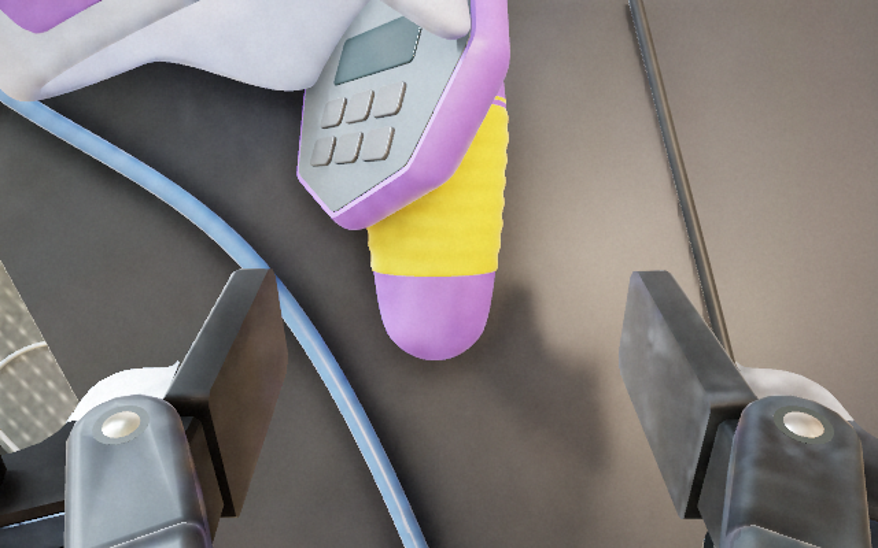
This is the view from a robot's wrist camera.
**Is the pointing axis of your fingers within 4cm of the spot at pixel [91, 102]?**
nope

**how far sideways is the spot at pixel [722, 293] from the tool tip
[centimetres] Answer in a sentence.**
To line the gripper up with the spot at pixel [722, 293], it needs to move 7.3cm right.

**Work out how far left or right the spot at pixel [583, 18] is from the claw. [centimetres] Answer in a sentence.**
The side offset from the fingertips to the spot at pixel [583, 18] works out to 3.7cm right.

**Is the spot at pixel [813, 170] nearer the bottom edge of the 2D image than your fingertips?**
Nope.

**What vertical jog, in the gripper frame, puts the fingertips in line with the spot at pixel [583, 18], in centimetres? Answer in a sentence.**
According to the wrist camera, the spot at pixel [583, 18] sits relative to the claw's center line at 4.2cm up.

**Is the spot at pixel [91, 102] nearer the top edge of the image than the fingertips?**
Yep.

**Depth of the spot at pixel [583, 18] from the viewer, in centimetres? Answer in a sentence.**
The camera depth at the spot at pixel [583, 18] is 17.7cm.

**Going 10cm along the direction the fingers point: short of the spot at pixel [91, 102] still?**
nope

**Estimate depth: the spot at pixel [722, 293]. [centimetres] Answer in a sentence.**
By my estimate, the spot at pixel [722, 293] is 17.1cm from the camera.

